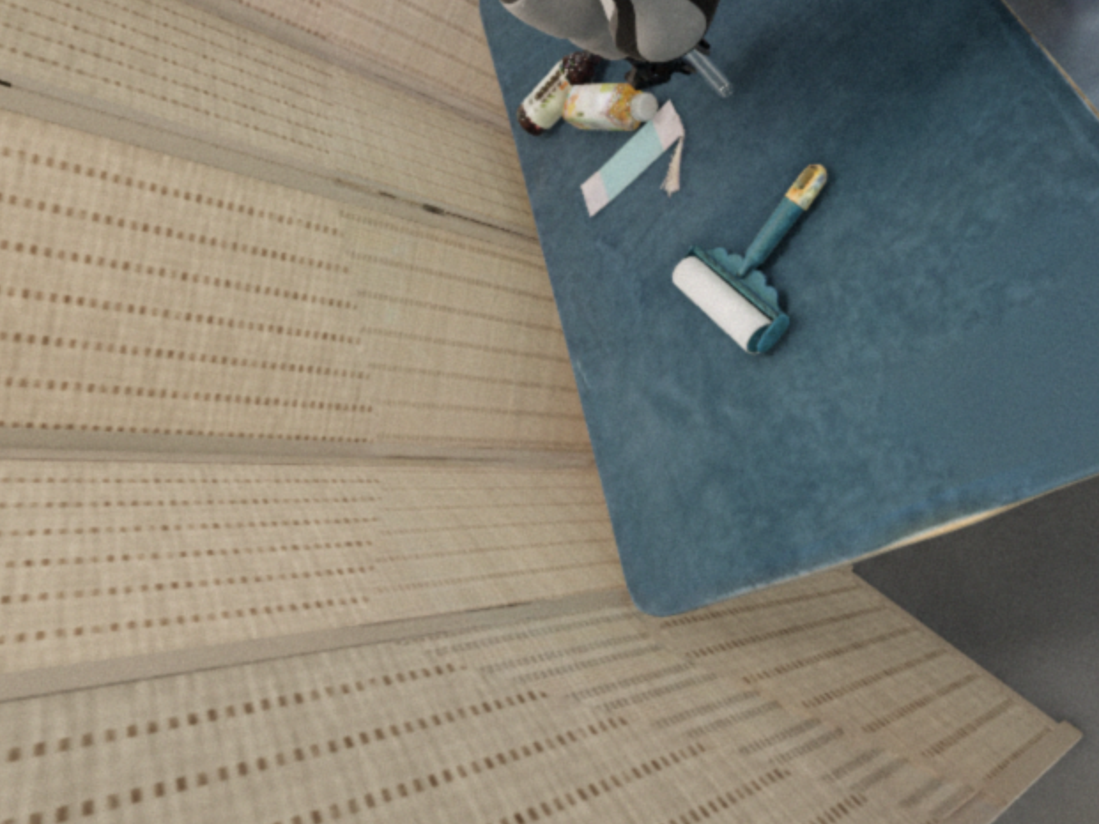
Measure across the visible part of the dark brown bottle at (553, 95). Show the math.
Actual size: about 17.0 cm
Opposite edges: (524, 129), (587, 58)
Apparent size = sqrt((587 - 524)^2 + (129 - 58)^2) = 95 px
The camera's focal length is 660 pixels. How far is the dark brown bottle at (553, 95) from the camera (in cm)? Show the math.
Depth = focal length * actual size / apparent size = 660 * 17.0 / 95 = 118.1 cm
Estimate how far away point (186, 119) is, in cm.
103.5
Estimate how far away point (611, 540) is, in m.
1.244
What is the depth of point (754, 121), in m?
0.856
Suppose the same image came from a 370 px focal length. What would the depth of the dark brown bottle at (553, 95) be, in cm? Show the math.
Depth = focal length * actual size / apparent size = 370 * 17.0 / 95 = 66.2 cm
